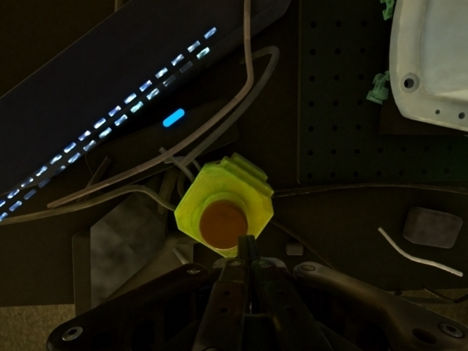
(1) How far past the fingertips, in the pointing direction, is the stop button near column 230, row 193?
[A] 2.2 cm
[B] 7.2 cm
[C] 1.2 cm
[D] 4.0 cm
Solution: B
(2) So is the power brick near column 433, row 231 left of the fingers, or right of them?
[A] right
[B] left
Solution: A
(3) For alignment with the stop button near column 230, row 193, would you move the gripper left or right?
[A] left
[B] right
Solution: A
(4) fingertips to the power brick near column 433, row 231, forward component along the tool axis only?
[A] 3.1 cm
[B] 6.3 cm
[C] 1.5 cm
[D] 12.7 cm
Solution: D
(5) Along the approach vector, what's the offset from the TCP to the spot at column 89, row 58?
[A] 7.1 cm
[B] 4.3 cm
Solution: A
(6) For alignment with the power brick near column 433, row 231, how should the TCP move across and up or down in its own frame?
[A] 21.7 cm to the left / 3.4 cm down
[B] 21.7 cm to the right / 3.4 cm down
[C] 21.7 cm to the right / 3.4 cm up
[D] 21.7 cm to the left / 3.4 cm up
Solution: B
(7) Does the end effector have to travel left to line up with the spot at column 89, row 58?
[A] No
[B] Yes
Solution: B
